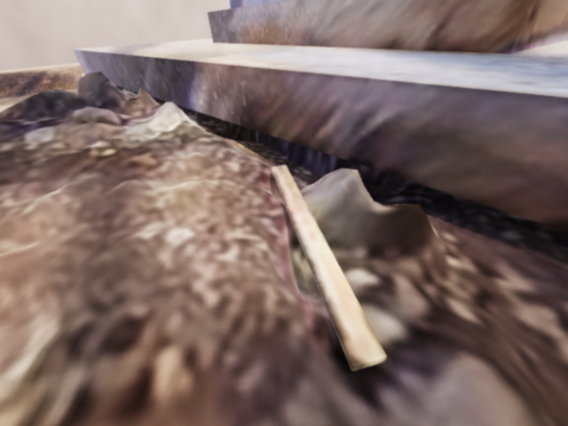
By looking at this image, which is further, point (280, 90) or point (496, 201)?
point (280, 90)

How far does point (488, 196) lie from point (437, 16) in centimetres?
21.9

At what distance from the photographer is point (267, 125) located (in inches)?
9.37

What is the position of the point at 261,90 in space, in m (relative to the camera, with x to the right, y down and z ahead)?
(-0.020, -0.111, 0.222)

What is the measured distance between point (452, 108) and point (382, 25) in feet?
0.750

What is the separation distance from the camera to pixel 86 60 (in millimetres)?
581

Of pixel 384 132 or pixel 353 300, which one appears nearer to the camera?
pixel 353 300

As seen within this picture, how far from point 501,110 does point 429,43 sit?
19.8 centimetres

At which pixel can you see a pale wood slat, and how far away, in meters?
(372, 351), 0.096 meters

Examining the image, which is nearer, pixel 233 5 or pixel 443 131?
pixel 443 131

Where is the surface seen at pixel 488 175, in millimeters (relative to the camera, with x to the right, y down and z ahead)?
(110, -20, 132)

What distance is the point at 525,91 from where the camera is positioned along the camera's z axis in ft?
0.364

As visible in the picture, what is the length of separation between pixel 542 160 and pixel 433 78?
6.9cm

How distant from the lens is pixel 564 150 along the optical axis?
0.109m

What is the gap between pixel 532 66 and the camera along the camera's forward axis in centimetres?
16.3

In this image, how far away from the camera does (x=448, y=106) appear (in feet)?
0.428

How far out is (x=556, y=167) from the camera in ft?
0.369

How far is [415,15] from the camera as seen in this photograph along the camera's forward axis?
0.846 feet
